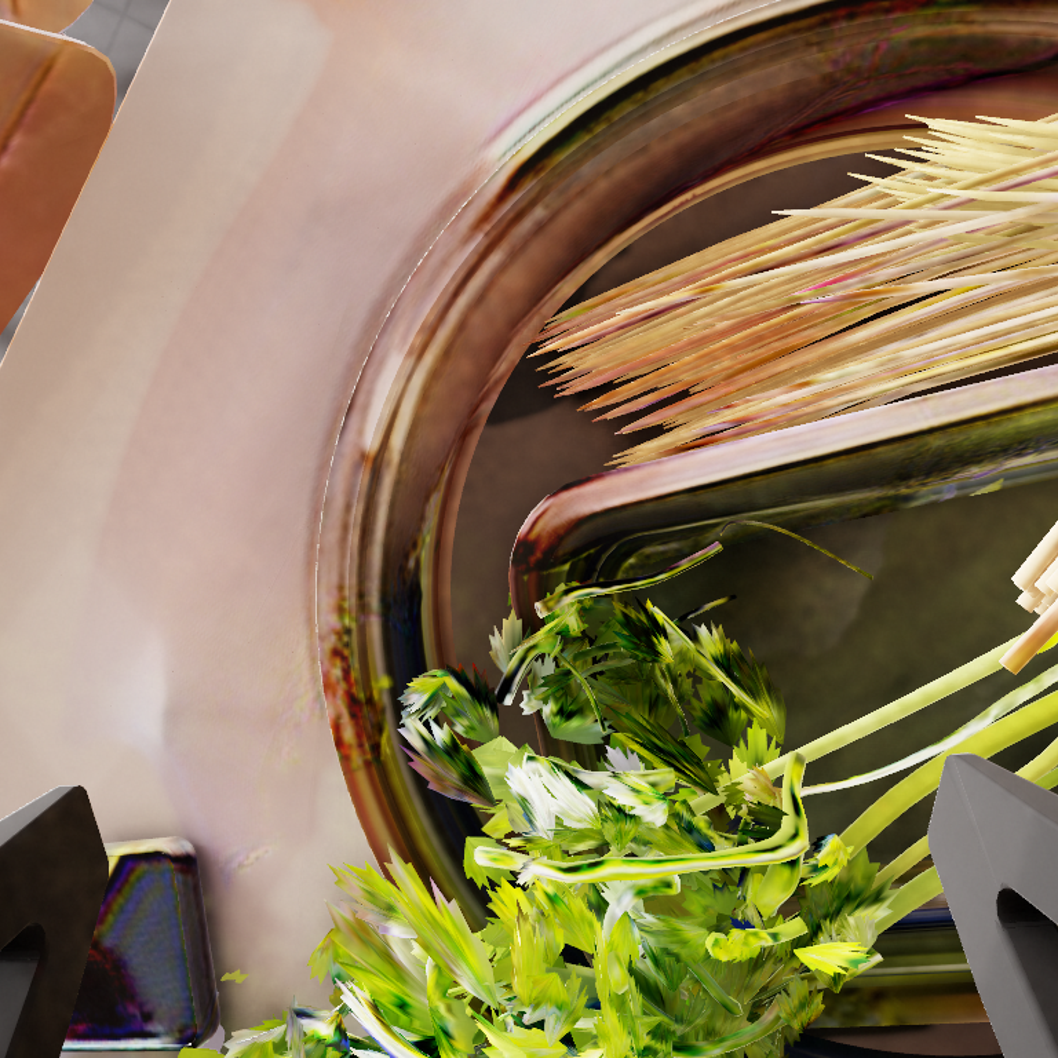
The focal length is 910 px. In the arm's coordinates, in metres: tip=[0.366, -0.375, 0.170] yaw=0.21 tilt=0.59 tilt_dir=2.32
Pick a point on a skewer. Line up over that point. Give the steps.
Skewer: at (995, 278)
Spot straight below the gripper: (723, 622)
Gap right in the image ~ 0.082 m
Gap up in the image ~ 0.097 m
Image right, in the arm's axes = (cos(yaw), sin(yaw)) = (cos(0.21), sin(0.21)) = (0.978, 0.208)
Image up, in the arm's axes = (-sin(yaw), cos(yaw)) = (-0.208, 0.978)
Move = gap right * image right + gap up * image up = 0.082 * (0.978, 0.208) + 0.097 * (-0.208, 0.978) = (0.060, 0.112) m
Goal = tip + move = (0.366, -0.375) + (0.060, 0.112) = (0.426, -0.263) m
Length of the move = sqrt(0.060**2 + 0.112**2) = 0.127 m
Lined up already (within 0.02 m)? 0.127 >= 0.02, so no
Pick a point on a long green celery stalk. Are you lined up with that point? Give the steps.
Long green celery stalk: at (842, 733)
Spot straight below the gripper: (723, 622)
Gap right in the image ~ 0.040 m
Gap up in the image ~ -0.030 m
Image right, in the arm's axes = (cos(yaw), sin(yaw)) = (cos(0.21), sin(0.21)) = (0.978, 0.208)
Image up, in the arm's axes = (-sin(yaw), cos(yaw)) = (-0.208, 0.978)
Move = gap right * image right + gap up * image up = 0.040 * (0.978, 0.208) + (-0.030) * (-0.208, 0.978) = (0.045, -0.021) m
Goal = tip + move = (0.366, -0.375) + (0.045, -0.021) = (0.411, -0.396) m
Length of the move = sqrt(0.045**2 + (-0.021)**2) = 0.050 m
Lined up (within 0.02 m)? 0.050 >= 0.02, so no
